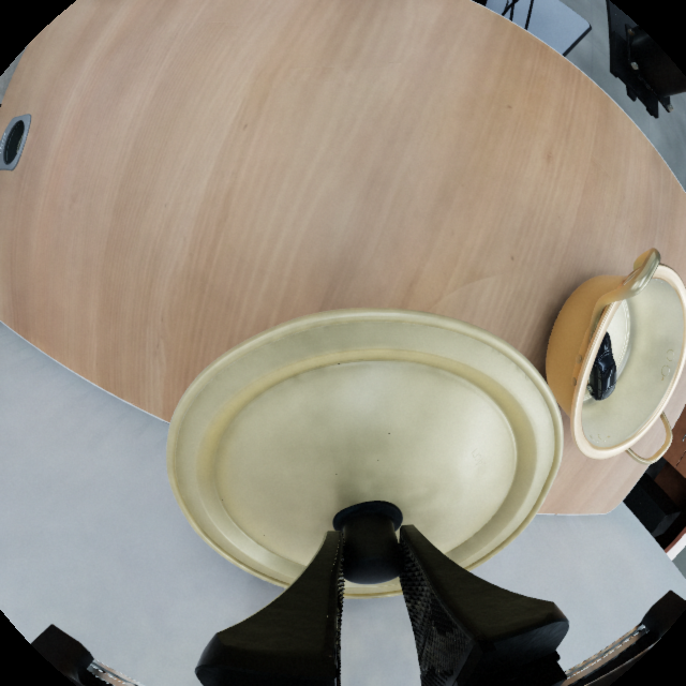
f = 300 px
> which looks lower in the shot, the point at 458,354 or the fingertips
The fingertips
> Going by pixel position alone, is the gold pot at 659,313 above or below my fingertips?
Above
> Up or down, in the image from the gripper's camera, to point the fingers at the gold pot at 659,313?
Up
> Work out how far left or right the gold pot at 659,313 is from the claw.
Right 27.5cm
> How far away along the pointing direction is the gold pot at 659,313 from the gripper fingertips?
6.4cm
